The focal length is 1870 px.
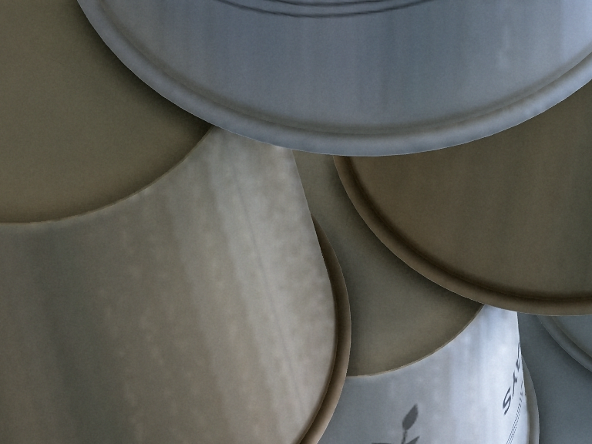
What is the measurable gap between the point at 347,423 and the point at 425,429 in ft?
0.05

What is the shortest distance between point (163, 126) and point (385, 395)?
0.293 ft

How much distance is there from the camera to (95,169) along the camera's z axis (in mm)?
213

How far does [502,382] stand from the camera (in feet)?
1.05

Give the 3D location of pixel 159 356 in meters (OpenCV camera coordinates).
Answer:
(-0.017, 0.017, 0.234)

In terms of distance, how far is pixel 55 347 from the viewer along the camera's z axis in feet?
0.74

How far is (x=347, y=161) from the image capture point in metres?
0.30

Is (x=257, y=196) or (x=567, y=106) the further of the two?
(x=567, y=106)

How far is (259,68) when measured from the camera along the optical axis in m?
0.20

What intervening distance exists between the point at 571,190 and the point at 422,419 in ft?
0.18

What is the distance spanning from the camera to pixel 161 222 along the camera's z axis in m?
0.21

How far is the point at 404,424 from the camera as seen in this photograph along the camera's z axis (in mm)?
301

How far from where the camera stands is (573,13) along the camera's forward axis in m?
0.20

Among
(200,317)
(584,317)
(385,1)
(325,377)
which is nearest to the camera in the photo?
(385,1)

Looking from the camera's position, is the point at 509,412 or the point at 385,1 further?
the point at 509,412

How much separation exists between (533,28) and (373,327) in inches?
4.02

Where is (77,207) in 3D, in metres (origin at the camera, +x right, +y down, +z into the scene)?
(-0.025, -0.002, 0.211)

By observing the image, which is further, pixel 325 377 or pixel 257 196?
pixel 325 377

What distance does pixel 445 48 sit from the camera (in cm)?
19.7

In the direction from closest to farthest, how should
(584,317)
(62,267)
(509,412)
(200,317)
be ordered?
(62,267) < (200,317) < (509,412) < (584,317)

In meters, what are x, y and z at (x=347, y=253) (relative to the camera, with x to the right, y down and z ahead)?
(0.008, 0.005, 0.300)

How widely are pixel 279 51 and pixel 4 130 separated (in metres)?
0.04
